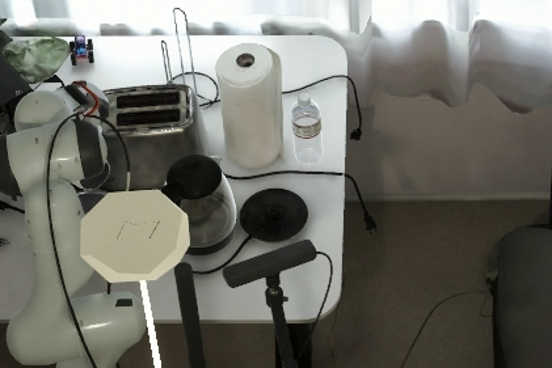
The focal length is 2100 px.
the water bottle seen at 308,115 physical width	0.06 meters
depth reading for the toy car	4.77 meters
